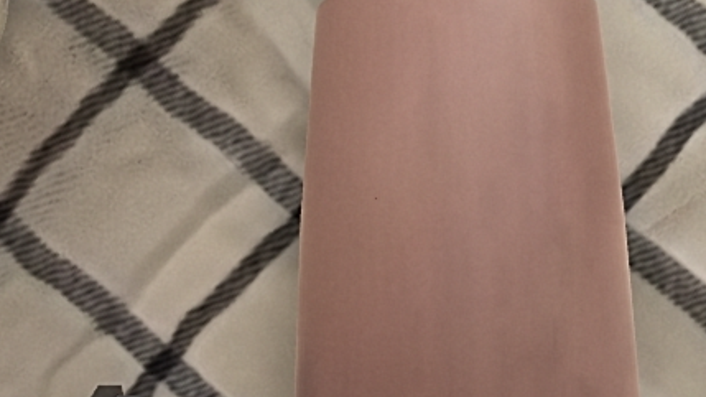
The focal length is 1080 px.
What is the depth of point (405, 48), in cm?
19.6
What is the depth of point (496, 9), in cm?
19.6
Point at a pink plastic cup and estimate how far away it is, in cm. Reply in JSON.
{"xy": [486, 282], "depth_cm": 19.2}
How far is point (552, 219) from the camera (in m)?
0.197
